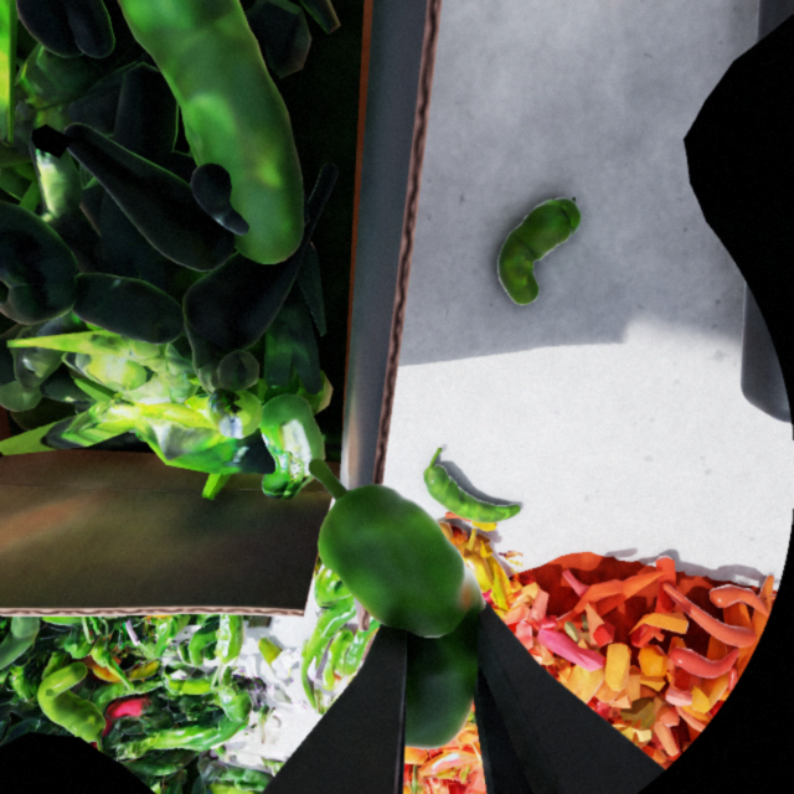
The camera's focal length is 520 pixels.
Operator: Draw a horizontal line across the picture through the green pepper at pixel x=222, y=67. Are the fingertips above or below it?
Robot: below
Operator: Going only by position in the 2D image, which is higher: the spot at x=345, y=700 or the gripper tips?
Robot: the gripper tips
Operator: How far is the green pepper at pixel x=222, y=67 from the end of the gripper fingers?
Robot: 0.159 metres
